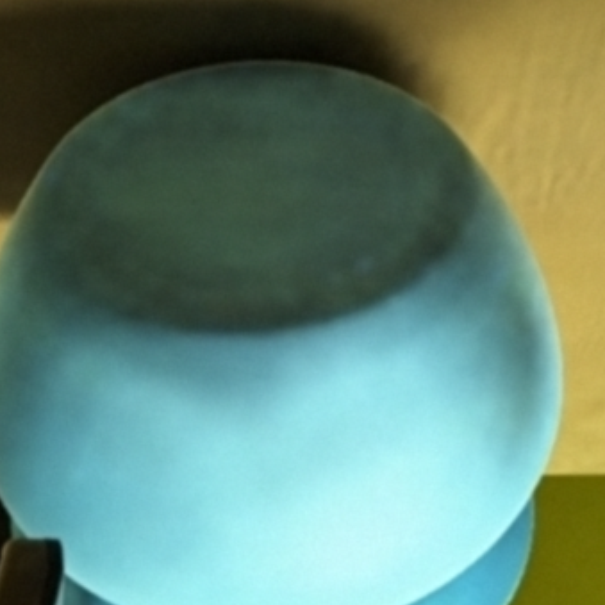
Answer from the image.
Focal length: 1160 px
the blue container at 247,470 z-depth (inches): 6.1
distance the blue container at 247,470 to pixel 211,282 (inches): 1.0
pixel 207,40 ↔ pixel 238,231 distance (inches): 1.7
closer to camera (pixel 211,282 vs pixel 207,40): pixel 211,282
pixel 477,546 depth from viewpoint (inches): 7.0
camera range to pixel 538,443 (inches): 7.1
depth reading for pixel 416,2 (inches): 7.3
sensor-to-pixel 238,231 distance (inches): 6.6
